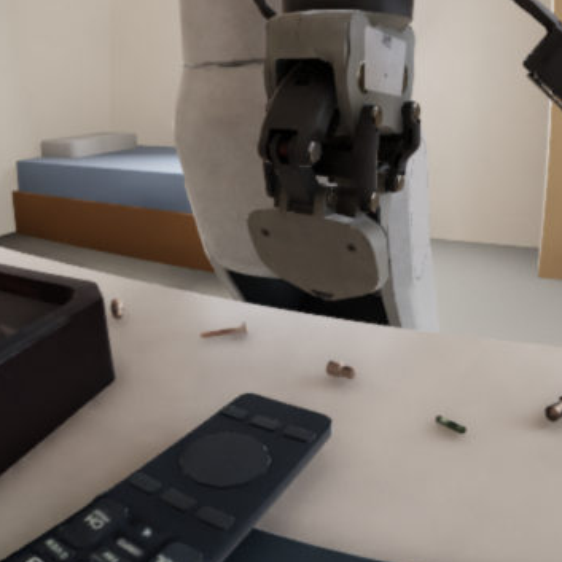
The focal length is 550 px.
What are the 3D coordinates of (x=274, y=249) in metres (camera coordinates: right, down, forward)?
(-0.003, -0.014, 0.236)

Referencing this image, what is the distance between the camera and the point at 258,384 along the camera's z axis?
0.885 feet

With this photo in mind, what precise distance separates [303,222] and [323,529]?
114 mm

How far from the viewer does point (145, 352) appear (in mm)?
301

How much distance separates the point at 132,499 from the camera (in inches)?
6.33

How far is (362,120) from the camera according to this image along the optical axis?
19.5 cm

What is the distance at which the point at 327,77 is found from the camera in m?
0.19

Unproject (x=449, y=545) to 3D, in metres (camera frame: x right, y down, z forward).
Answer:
(0.051, 0.089, 0.162)

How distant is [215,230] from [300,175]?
1.033 feet

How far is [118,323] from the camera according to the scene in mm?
336

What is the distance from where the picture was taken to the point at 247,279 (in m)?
0.68

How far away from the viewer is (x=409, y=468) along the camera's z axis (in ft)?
0.67

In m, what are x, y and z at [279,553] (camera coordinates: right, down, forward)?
(-0.003, 0.083, 0.155)

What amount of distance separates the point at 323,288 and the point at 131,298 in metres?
0.18

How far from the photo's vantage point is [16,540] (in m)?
0.16
